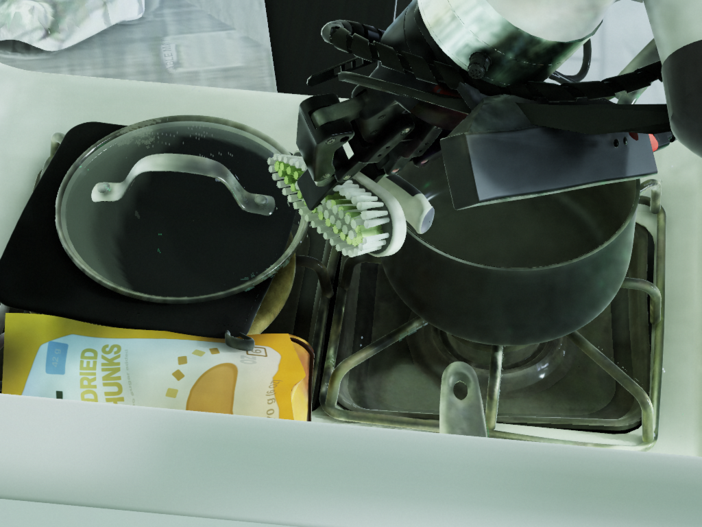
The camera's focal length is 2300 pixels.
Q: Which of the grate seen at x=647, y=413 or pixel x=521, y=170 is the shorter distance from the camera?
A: Pixel x=521, y=170.
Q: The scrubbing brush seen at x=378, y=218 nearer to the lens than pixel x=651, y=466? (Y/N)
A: N.
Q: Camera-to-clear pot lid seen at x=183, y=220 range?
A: 1.5m.
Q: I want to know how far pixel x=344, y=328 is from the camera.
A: 1.5m.
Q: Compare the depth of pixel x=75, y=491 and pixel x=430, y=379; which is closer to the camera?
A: Pixel x=75, y=491.
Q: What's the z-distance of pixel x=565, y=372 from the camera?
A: 1.5m.
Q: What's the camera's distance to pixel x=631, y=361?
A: 1.5m.
